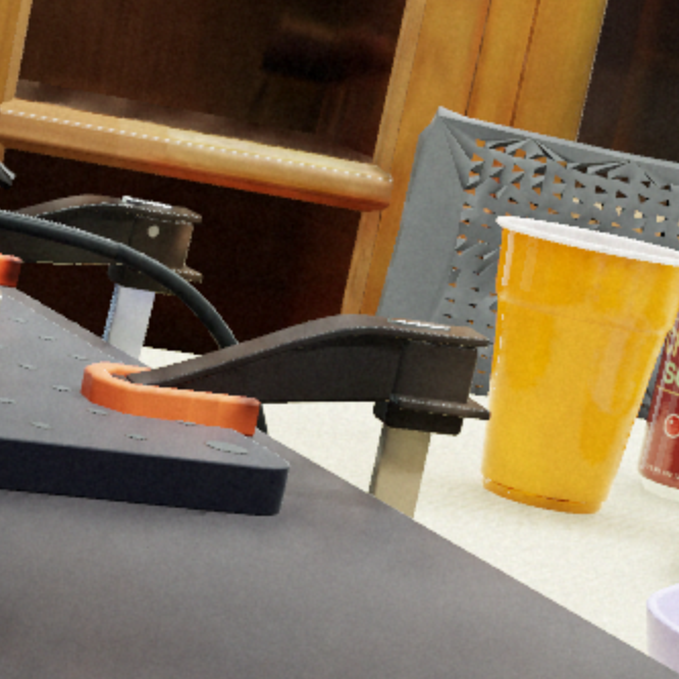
[request] So how far away from us is point 512,35 in this picture?
[reply] Approximately 78.8 in.
[request] How far is the orange cup located at 555,437 from me, looking through this camera?
[reply] Approximately 41.7 in.
[request] quick q: point 166,561 farther from cam than point 639,329? Write 1 for yes and 0 for no.
[reply] 0
